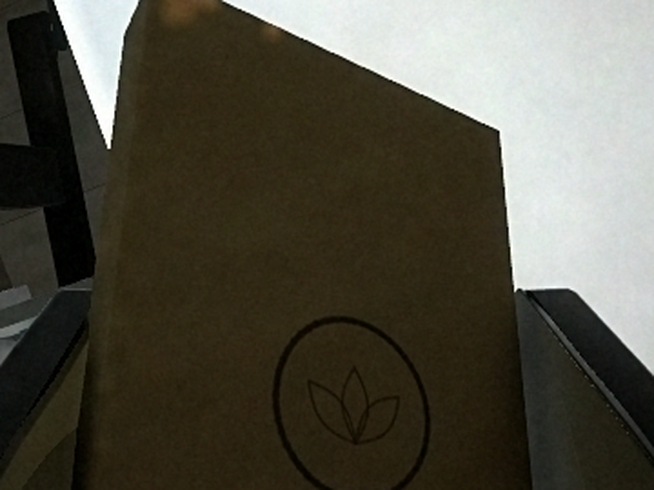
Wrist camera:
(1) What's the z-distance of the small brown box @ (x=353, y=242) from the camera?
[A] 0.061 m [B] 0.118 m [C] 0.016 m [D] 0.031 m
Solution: A
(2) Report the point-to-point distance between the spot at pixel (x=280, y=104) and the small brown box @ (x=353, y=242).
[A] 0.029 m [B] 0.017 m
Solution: B
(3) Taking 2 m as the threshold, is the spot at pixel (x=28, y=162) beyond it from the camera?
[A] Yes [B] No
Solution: B
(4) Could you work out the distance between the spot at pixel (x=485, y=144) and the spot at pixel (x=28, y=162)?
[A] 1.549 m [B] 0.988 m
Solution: B
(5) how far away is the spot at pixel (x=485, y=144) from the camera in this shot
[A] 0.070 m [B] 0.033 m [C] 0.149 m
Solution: A
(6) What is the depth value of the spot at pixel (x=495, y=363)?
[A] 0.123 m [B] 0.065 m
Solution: B
